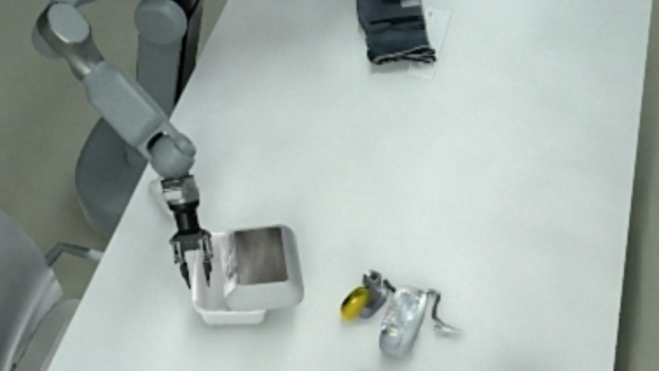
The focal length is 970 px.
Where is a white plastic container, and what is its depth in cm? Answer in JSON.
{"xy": [250, 275], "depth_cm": 210.3}
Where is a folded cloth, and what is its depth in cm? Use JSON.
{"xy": [404, 28], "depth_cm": 271.9}
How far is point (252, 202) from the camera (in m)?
2.399
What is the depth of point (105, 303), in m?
2.235
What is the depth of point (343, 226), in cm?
234.6
